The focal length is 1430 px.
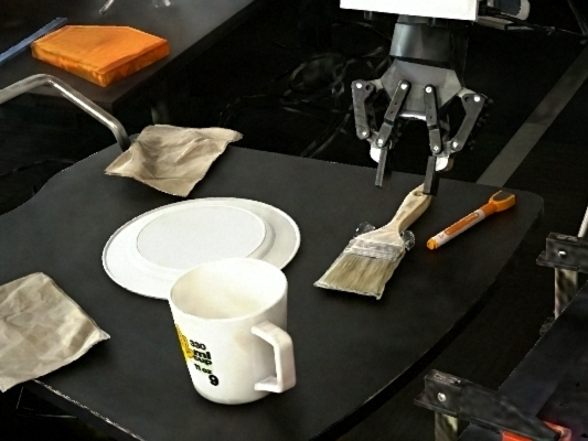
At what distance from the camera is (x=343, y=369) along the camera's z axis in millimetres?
1179

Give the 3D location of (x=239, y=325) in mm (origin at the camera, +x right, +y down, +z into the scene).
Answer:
(-41, 81, 1100)

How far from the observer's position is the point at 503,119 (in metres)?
3.185

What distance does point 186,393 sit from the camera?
46.08 inches

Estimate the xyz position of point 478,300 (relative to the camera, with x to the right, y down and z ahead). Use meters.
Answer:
(0.162, 0.070, 1.258)

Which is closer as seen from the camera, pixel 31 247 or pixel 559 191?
pixel 31 247

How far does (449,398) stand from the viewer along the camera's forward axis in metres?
0.957

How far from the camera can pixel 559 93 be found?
3.280m

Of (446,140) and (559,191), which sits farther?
(559,191)

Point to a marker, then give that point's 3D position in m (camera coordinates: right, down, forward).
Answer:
(461, 225), at (0.158, 0.005, 1.352)

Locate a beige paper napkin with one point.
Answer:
(31,309)

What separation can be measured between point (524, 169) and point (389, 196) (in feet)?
5.194

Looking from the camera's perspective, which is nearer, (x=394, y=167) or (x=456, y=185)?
(x=456, y=185)

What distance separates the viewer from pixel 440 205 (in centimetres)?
140.9

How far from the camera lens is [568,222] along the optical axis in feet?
9.057

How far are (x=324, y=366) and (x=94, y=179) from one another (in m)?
0.449

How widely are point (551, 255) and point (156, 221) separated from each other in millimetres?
445

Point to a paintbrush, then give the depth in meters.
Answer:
(365, 275), 1.283 meters

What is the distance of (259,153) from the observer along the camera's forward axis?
154.7 centimetres

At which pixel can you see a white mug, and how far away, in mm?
[233,351], 1113 mm

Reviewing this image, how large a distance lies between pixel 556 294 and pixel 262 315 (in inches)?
9.23
